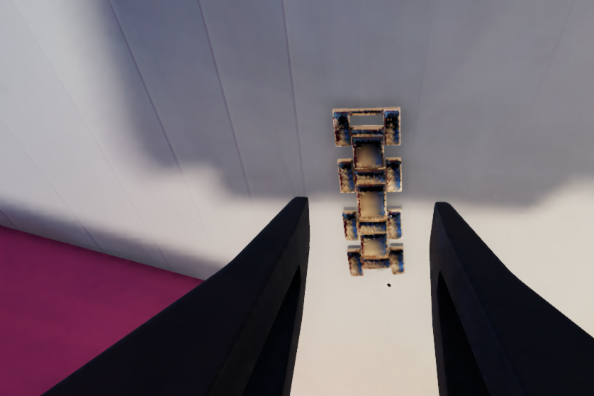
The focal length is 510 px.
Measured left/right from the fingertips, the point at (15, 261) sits 9.7 cm left.
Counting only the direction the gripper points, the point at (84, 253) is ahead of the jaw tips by 1.8 cm.
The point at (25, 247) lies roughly 10.2 cm from the fingertips.
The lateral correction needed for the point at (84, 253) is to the left.
